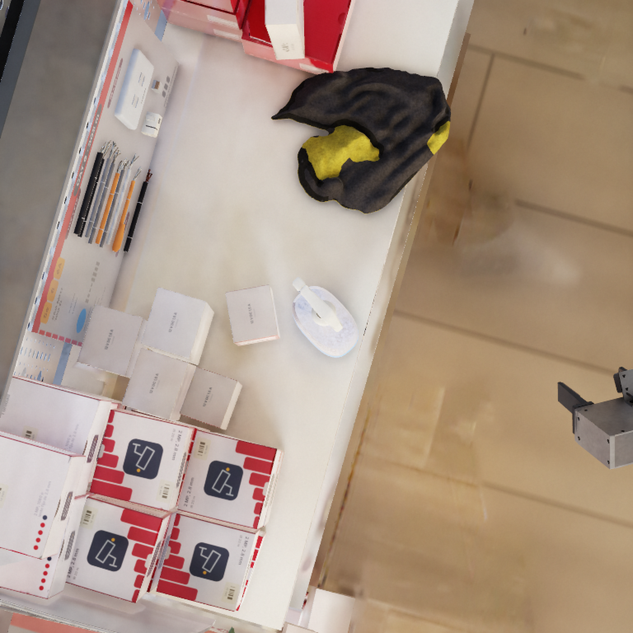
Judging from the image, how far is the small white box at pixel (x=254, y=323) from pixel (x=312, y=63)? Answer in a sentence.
Between the small white box at pixel (x=254, y=323) and pixel (x=312, y=63), the distance is 0.35 meters.
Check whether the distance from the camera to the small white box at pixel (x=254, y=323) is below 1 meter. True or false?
false
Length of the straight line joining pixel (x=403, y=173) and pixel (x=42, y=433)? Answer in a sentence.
The 3D distance between pixel (x=403, y=173) and pixel (x=42, y=433) comes to 0.64 meters.
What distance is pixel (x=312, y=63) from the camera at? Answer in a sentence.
In camera coordinates, pixel (x=312, y=63) has a depth of 2.14 meters.
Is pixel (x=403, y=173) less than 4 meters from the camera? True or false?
true
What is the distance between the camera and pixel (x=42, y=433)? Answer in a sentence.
From where the picture was taken, pixel (x=42, y=433) is about 1.82 meters away.
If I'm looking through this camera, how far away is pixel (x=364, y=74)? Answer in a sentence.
The distance between the camera and pixel (x=364, y=74) comes out to 2.19 meters.
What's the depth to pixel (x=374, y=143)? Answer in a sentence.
In this image, the depth of pixel (x=374, y=143) is roughly 2.19 meters.
